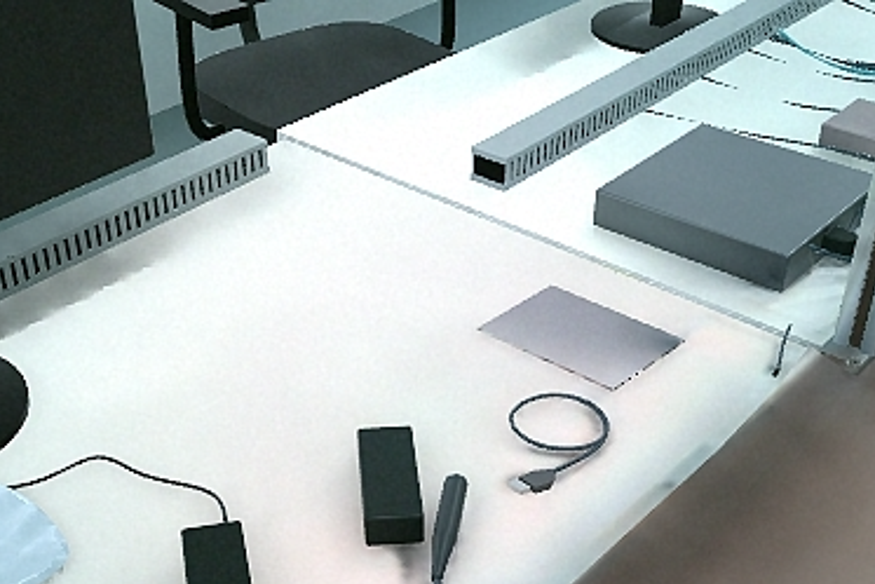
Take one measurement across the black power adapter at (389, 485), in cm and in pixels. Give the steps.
Real span ≈ 4.4 cm
Endpoints: (361, 487), (419, 483)
Span in the image = √((419 - 361)² + (487 - 483)²) = 58 px
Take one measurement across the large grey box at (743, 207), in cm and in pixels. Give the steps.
Real span ≈ 22.0 cm
Endpoints: (624, 172), (825, 232)
Span in the image = √((825 - 624)² + (232 - 172)²) = 210 px
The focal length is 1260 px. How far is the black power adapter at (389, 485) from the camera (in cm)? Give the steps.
Distance from the camera = focal length × real span / span in the image = 1260 × 4.4 / 58 = 95.6 cm
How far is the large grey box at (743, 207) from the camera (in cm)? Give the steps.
Distance from the camera = focal length × real span / span in the image = 1260 × 22.0 / 210 = 132.0 cm
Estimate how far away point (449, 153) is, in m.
1.469
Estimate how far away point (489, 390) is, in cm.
108.9
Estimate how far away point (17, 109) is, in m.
1.032
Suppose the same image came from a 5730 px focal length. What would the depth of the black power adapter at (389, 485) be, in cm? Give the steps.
Distance from the camera = focal length × real span / span in the image = 5730 × 4.4 / 58 = 434.7 cm
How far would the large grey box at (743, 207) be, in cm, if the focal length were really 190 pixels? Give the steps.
Distance from the camera = focal length × real span / span in the image = 190 × 22.0 / 210 = 19.9 cm
